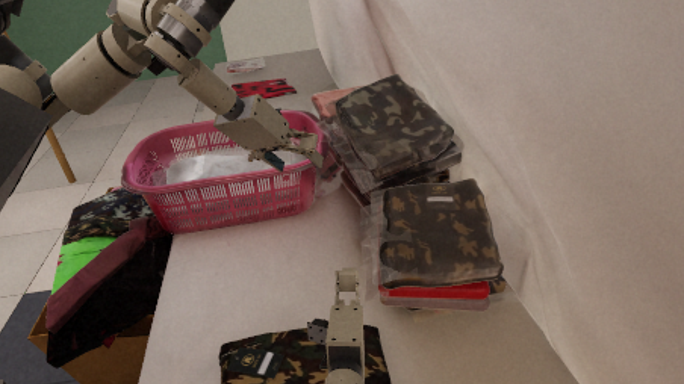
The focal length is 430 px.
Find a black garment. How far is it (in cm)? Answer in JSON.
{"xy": [121, 292], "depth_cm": 95.2}
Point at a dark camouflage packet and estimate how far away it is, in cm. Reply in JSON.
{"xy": [415, 229], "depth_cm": 81.8}
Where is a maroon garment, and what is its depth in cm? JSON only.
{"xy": [82, 291], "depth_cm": 92.6}
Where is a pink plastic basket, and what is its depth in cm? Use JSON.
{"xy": [144, 165], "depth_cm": 119.5}
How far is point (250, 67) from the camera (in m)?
2.33
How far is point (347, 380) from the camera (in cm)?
44.1
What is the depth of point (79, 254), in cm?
108.1
